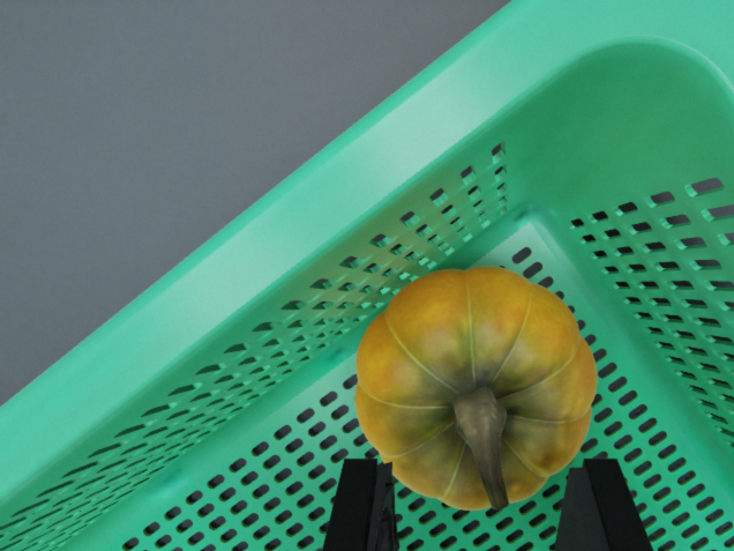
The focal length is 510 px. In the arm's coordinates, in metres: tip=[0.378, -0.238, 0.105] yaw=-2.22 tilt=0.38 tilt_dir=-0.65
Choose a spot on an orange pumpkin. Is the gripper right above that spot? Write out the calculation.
Orange pumpkin: pixel (486, 340)
Going straight down, the gripper lands at: (469, 428)
Offset right in the picture ≈ 0.005 m
Offset up in the picture ≈ 0.024 m
Picture right, in the arm's axes = (cos(yaw), sin(yaw)) = (cos(-2.22), sin(-2.22)) = (-0.605, -0.797)
Picture up, in the arm's axes = (-sin(yaw), cos(yaw)) = (0.797, -0.605)
Move = offset right · picture right + offset up · picture up = 0.005 · (-0.605, -0.797) + 0.024 · (0.797, -0.605) = (0.016, -0.019) m
Goal = tip + move = (0.378, -0.238) + (0.016, -0.019) = (0.394, -0.257) m
Distance to move = √(0.016² + (-0.019)²) = 0.025 m
Lined up (within 0.02 m)? 0.025 ≥ 0.02, so no
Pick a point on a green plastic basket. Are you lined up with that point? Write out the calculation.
Green plastic basket: pixel (157, 389)
Going straight down, the gripper lands at: (469, 428)
Offset right in the picture ≈ -0.066 m
Offset up in the picture ≈ 0.027 m
Picture right, in the arm's axes = (cos(yaw), sin(yaw)) = (cos(-2.22), sin(-2.22)) = (-0.605, -0.797)
Picture up, in the arm's axes = (-sin(yaw), cos(yaw)) = (0.797, -0.605)
Move = offset right · picture right + offset up · picture up = -0.066 · (-0.605, -0.797) + 0.027 · (0.797, -0.605) = (0.061, 0.036) m
Goal = tip + move = (0.378, -0.238) + (0.061, 0.036) = (0.439, -0.202) m
Distance to move = √(0.061² + 0.036²) = 0.071 m
Lined up (within 0.02 m)? 0.071 ≥ 0.02, so no
